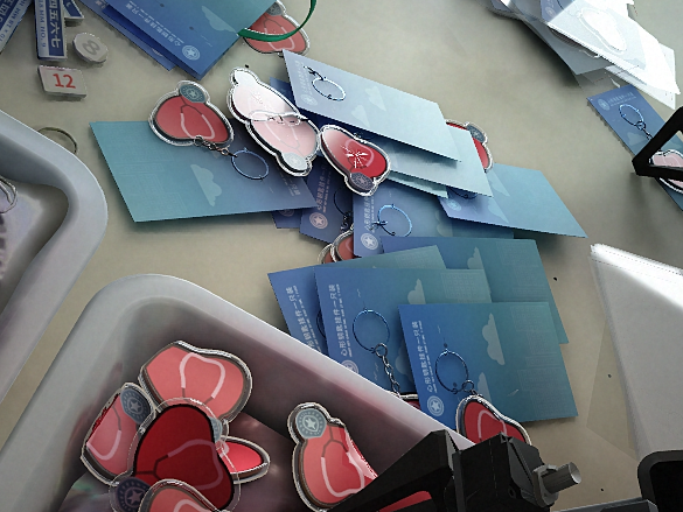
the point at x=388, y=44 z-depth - 35.5 inches.
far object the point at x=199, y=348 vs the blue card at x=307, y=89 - The blue card at x=307, y=89.
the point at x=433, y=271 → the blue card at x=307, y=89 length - 6.4 inches.
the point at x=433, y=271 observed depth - 28.6 inches.
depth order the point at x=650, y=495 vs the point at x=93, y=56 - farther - The point at x=93, y=56.
